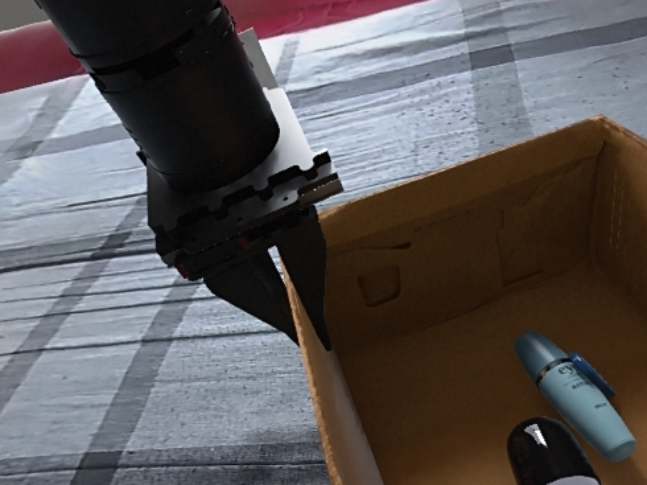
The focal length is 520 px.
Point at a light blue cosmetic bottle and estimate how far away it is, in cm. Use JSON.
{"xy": [621, 442], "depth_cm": 26.0}
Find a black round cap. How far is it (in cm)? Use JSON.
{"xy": [543, 483], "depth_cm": 24.0}
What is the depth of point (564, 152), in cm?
32.4
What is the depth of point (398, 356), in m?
0.360
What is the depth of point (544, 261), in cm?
37.1
